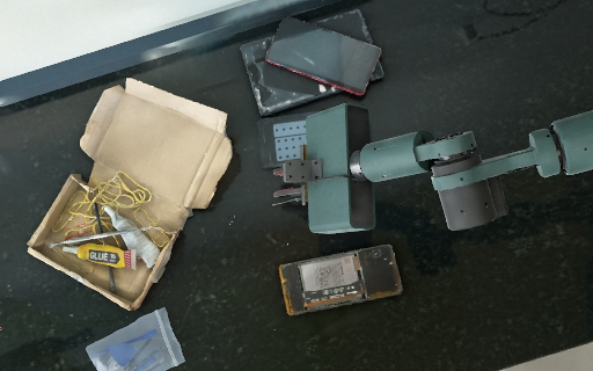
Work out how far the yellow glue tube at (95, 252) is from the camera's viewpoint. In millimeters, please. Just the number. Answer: 1040
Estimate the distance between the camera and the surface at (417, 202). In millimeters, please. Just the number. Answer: 1042
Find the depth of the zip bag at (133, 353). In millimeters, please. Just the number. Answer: 1015
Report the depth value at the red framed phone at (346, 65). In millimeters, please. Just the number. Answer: 1079
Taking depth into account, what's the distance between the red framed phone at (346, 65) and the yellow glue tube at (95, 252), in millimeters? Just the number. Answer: 443
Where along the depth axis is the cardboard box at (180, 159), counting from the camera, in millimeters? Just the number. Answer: 1062
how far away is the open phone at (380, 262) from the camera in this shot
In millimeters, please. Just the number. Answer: 1020
